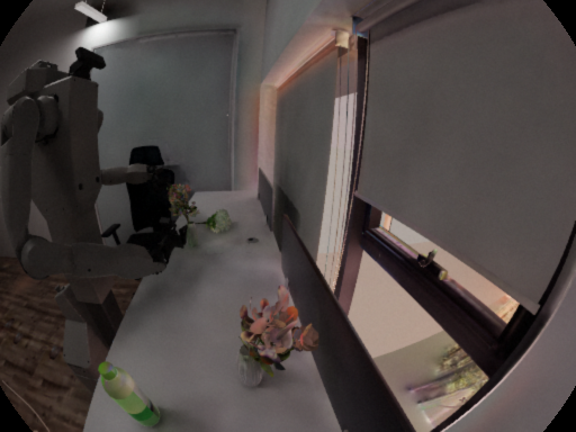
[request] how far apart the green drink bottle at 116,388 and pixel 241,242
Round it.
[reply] 94 centimeters
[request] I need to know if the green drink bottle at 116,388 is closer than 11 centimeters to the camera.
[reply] no
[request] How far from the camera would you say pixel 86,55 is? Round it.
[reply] 41 centimeters
